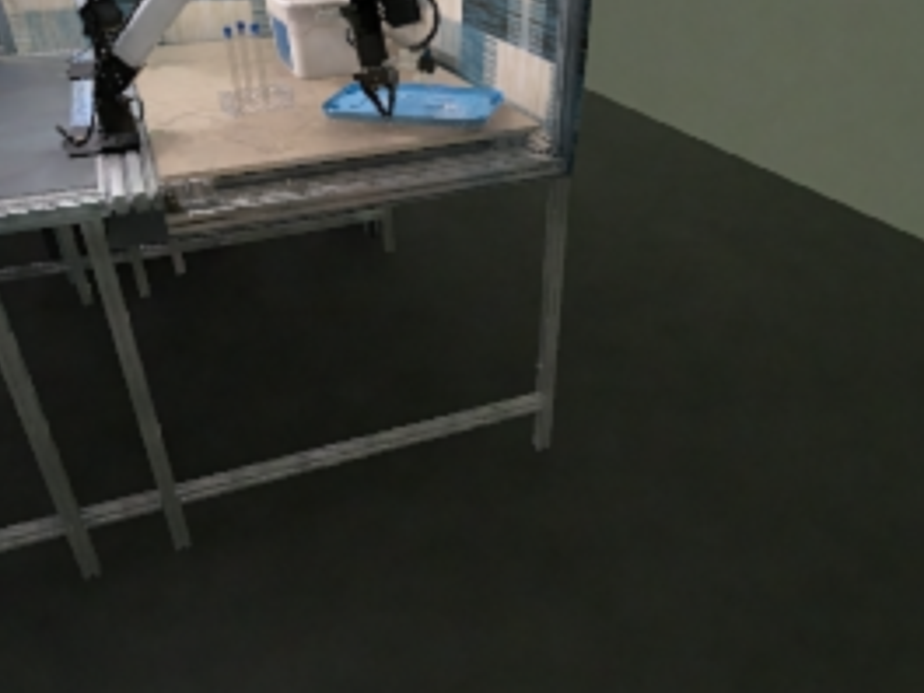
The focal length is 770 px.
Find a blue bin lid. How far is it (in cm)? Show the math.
Location: (442, 99)
Edges: (329, 99), (496, 109)
Size in pixels = √((496 - 329)² + (109 - 99)²) = 167 px
Physical size ≈ 34.8 cm
Distance from the camera = focal length · physical size / size in pixels = 770 · 34.8 / 167 = 160.5 cm
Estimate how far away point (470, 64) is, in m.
1.831
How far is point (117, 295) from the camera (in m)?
1.279
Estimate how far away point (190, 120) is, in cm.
153.2
